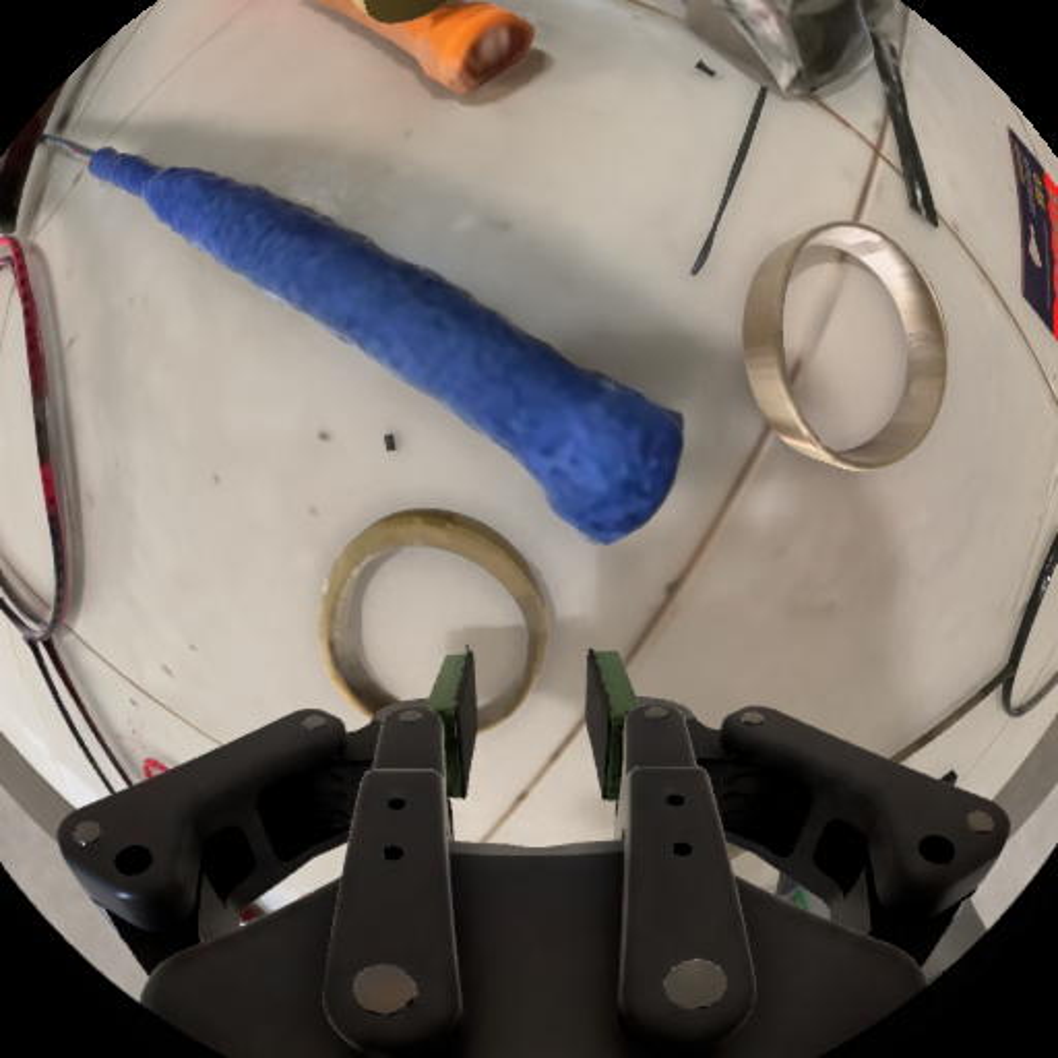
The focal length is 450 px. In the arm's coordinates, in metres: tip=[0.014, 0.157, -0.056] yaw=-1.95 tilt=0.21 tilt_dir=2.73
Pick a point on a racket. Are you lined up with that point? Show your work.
Racket: pixel (58, 596)
Spot straight below the gripper: (532, 642)
Gap right in the image: about -0.258 m
Gap up in the image: about 0.001 m
Image right, in the arm's axes = (cos(yaw), sin(yaw)) = (cos(-1.95), sin(-1.95)) = (-0.370, -0.929)
Image up, in the arm's axes = (-sin(yaw), cos(yaw)) = (0.929, -0.370)
Move = gap right * image right + gap up * image up = -0.258 * (-0.370, -0.929) + 0.001 * (0.929, -0.370) = (0.096, 0.239) m
New position = tip + move = (0.014, 0.157) + (0.096, 0.239) = (0.110, 0.396) m
Distance to move = sqrt(0.096^2 + 0.239^2) = 0.258 m
Lined up (within 0.02 m)? 0.258 >= 0.02, so no
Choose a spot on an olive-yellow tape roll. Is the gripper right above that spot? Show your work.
Olive-yellow tape roll: pixel (346, 674)
Spot straight below the gripper: (532, 642)
Gap right in the image: about -0.069 m
Gap up in the image: about -0.018 m
Image right, in the arm's axes = (cos(yaw), sin(yaw)) = (cos(-1.95), sin(-1.95)) = (-0.370, -0.929)
Image up, in the arm's axes = (-sin(yaw), cos(yaw)) = (0.929, -0.370)
Move = gap right * image right + gap up * image up = -0.069 * (-0.370, -0.929) + (-0.018) * (0.929, -0.370) = (0.009, 0.071) m
New position = tip + move = (0.014, 0.157) + (0.009, 0.071) = (0.023, 0.228) m
Distance to move = sqrt(0.009^2 + 0.071^2) = 0.072 m
Lined up (within 0.02 m)? 0.072 >= 0.02, so no
